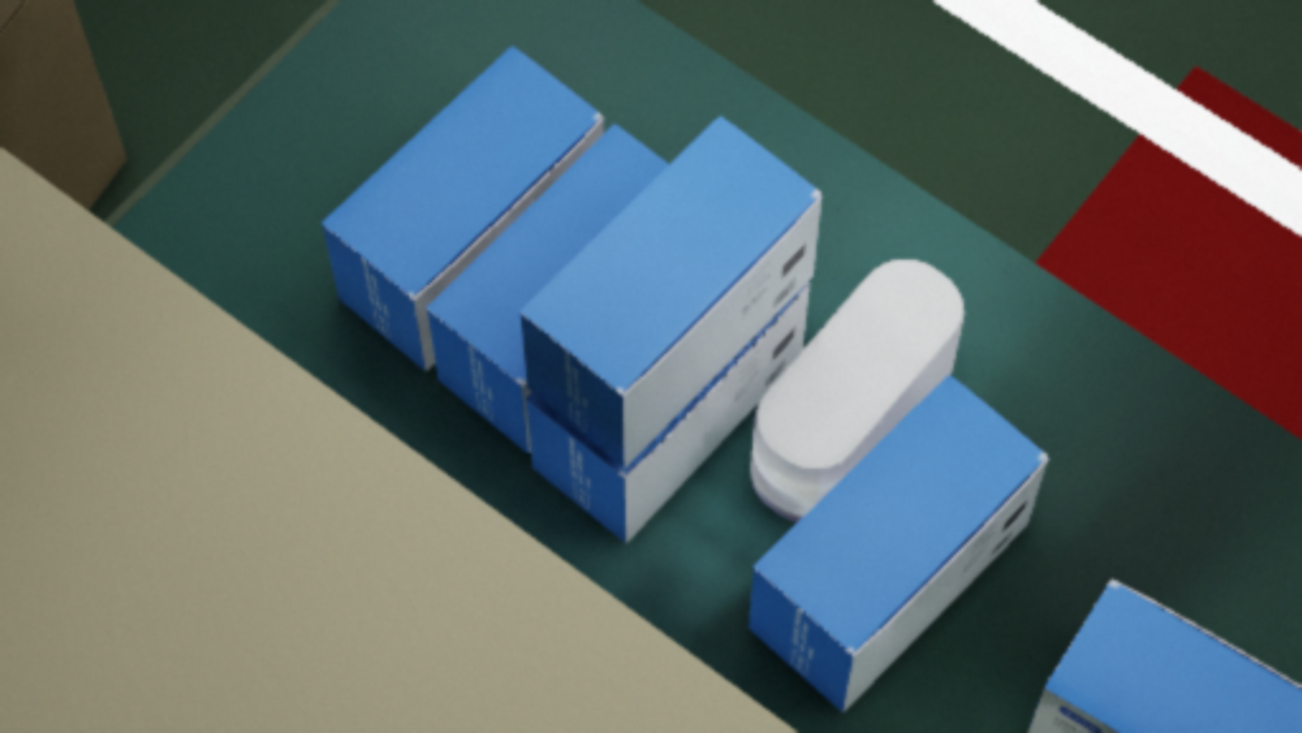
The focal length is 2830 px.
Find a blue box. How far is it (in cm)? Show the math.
Position in the image: (848, 571)
Opposite edges: (780, 656), (1011, 425)
Size in pixels = √((1011 - 780)² + (656 - 425)²) = 327 px
Real size ≈ 20.6 cm
Depth = focal length × real size / size in pixels = 2830 × 20.6 / 327 = 178.3 cm
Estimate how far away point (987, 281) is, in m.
1.921
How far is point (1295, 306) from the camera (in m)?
2.237
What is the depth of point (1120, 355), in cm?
189.7
